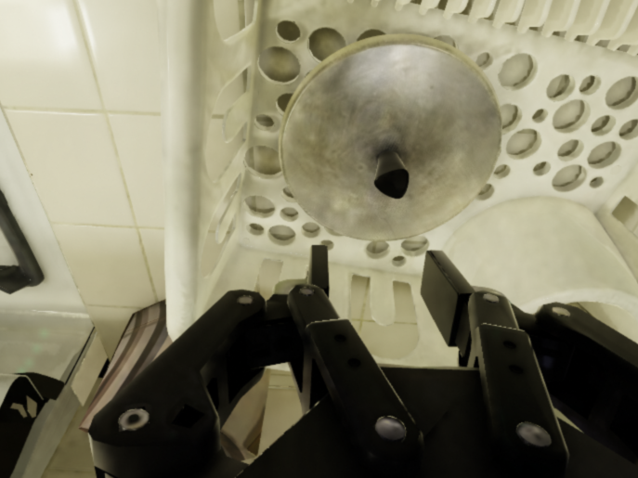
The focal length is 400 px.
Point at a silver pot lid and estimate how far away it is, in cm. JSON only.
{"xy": [415, 157], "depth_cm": 27.6}
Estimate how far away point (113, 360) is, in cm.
38.8
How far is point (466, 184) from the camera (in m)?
0.290
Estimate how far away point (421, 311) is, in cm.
34.4
